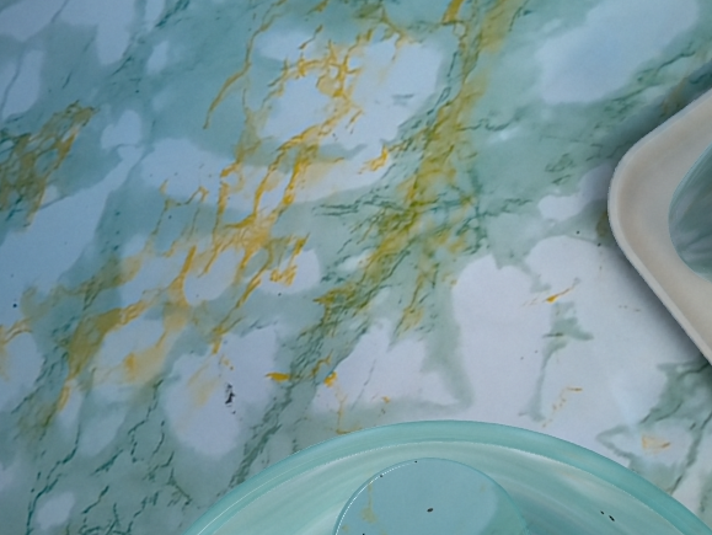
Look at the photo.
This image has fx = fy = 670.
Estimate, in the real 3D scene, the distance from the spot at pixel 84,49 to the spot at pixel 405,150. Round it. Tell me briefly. It's about 6 inches.
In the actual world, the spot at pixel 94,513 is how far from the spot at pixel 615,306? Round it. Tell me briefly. Straight line: 9 inches.
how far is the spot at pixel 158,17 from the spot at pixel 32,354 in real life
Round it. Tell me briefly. I'd say 6 inches.
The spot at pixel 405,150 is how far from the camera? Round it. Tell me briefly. I'd say 12 inches.
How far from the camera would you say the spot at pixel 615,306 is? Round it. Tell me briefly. That's 11 inches.
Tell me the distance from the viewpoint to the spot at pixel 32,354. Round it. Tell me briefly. It's about 11 inches away.
